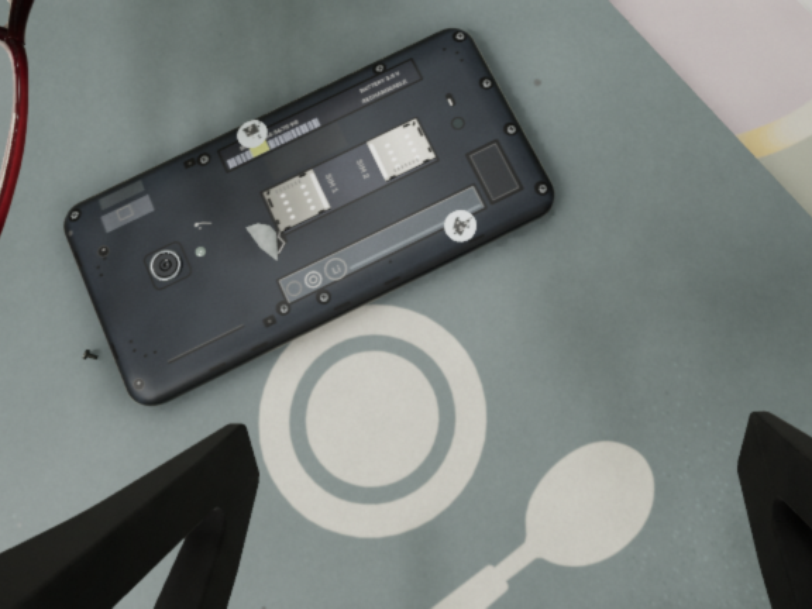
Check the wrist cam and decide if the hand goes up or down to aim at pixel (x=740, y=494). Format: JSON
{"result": "down"}
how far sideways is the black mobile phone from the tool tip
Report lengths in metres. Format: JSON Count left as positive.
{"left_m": 0.051}
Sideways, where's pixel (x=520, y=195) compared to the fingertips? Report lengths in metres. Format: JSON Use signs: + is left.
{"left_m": -0.007}
